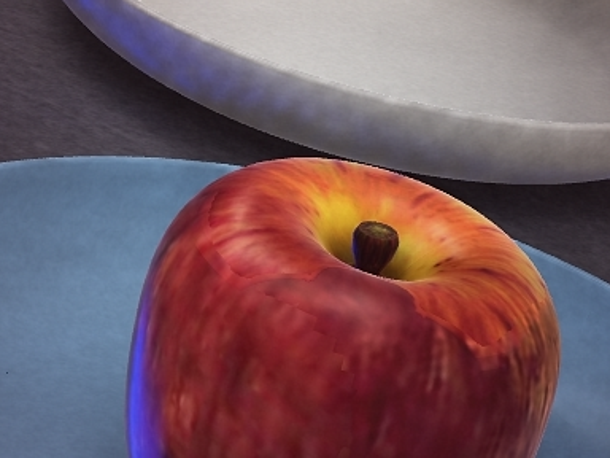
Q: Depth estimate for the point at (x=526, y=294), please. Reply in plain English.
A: Depth: 434 mm.
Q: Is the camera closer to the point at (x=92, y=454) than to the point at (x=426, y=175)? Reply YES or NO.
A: YES.
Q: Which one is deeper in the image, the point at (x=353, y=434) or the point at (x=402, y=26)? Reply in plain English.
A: I'd go with the point at (x=402, y=26).
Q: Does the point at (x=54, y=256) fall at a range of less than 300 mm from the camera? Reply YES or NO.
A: NO.
